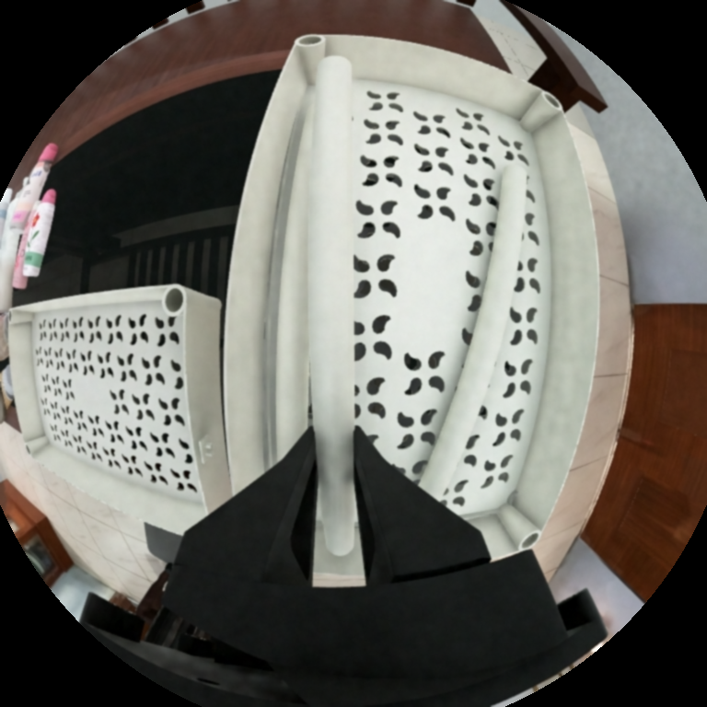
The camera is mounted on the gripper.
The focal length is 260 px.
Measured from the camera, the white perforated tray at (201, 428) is 15cm away.
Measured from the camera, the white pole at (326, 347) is 9cm away.
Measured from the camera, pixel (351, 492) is 10cm away.
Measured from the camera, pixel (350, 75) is 7cm away.
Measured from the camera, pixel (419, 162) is 13cm away.
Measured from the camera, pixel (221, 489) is 17cm away.
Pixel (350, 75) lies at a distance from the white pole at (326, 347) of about 13cm.
